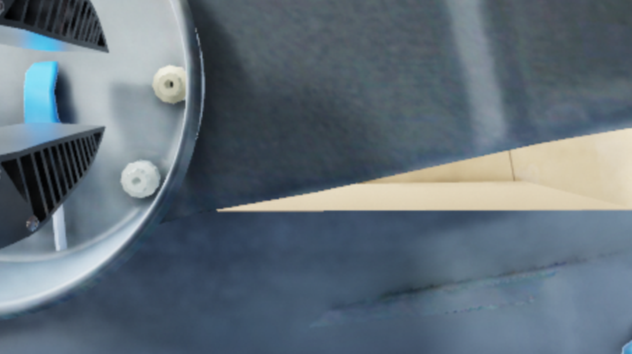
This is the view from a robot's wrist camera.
[INFO] the small cream nut at (161, 84) distance to camera: 8 inches
[INFO] L/R of the small cream nut at (161, 84) w.r.t. gripper: Right
[INFO] the small nut at (143, 172) distance to camera: 8 inches
[INFO] TCP aim correction toward the spot at (415, 269): 5 inches right, 4 inches down
[INFO] gripper lateral delta to the spot at (405, 91): 5 inches right
